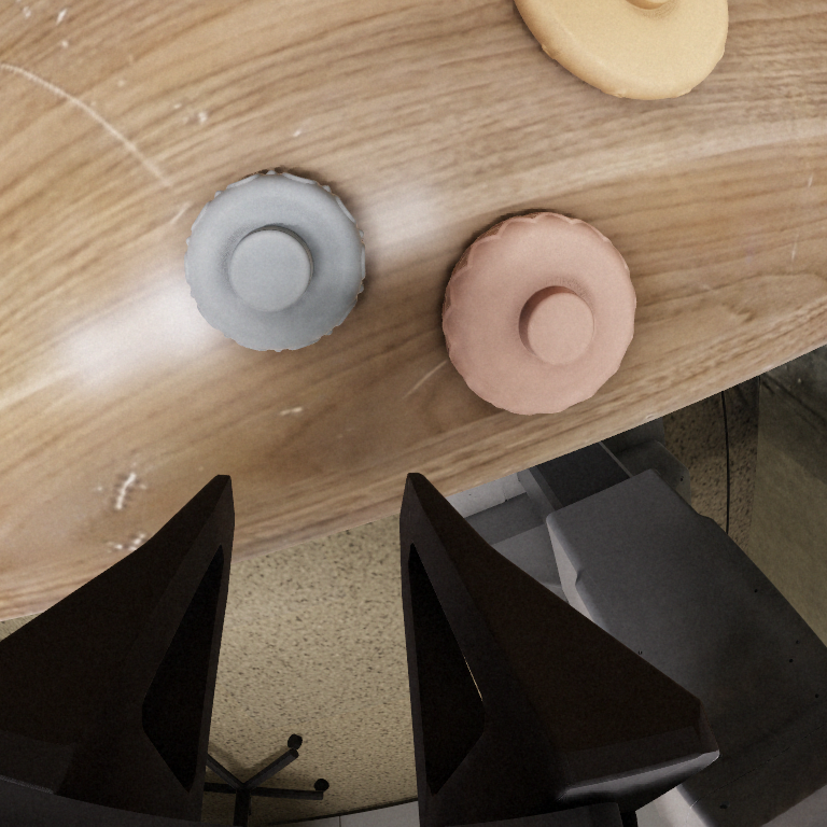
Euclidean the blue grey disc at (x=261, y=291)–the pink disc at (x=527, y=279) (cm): 9
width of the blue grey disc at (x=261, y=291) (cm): 6
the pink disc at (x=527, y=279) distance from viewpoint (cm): 17
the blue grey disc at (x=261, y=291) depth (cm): 16
